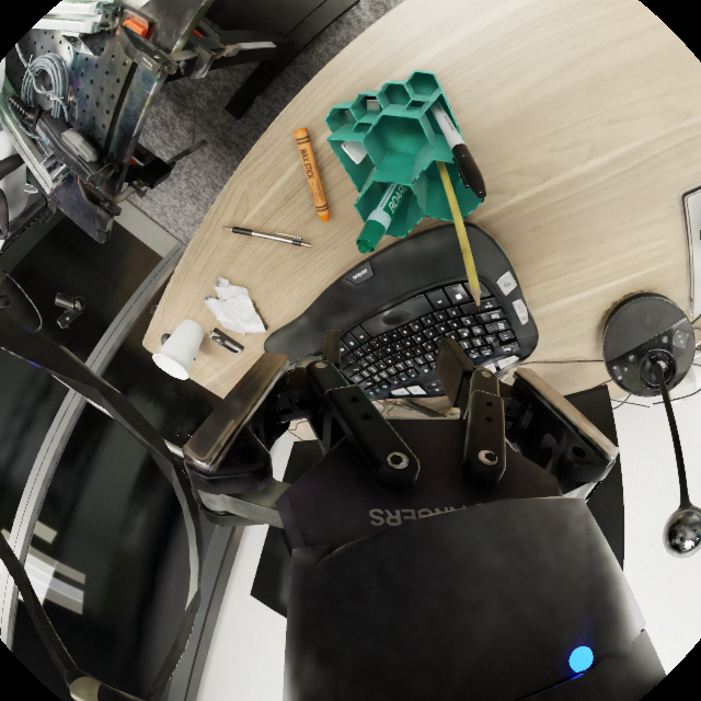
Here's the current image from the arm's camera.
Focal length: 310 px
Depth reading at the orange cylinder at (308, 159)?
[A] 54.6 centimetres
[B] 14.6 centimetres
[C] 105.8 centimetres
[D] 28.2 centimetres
[D] 28.2 centimetres
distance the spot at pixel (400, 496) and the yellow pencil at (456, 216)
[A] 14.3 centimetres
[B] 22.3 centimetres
[B] 22.3 centimetres
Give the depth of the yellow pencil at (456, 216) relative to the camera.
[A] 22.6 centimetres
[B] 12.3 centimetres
[A] 22.6 centimetres
